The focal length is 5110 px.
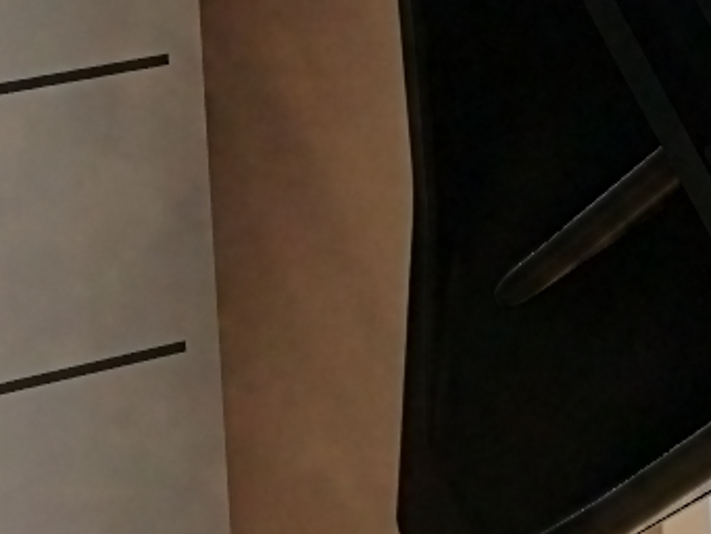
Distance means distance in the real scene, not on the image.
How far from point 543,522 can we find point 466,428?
11 millimetres

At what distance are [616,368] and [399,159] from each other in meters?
0.19

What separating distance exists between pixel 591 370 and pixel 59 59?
0.651ft

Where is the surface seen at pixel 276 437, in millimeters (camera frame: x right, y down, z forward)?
(-10, 22, 656)

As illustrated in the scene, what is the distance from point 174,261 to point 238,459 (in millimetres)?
28

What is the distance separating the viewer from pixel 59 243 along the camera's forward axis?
2.098 ft

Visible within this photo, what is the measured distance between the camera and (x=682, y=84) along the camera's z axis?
1.307 feet

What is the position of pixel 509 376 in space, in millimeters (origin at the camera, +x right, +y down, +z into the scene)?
(14, 10, 458)

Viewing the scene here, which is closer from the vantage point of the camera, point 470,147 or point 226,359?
point 470,147

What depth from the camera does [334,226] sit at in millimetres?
642

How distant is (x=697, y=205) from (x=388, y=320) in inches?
9.46

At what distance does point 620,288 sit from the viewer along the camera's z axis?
0.45 meters

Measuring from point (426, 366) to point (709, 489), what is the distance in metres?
0.03

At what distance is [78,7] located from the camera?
63.8 centimetres

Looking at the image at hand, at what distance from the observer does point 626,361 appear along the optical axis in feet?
1.47

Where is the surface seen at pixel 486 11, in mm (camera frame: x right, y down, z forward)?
(11, -22, 447)

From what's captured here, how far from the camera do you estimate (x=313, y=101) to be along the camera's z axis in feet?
2.10

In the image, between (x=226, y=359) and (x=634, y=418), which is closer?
(x=634, y=418)

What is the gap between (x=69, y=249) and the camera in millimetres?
641

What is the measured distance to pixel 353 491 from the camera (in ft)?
2.12
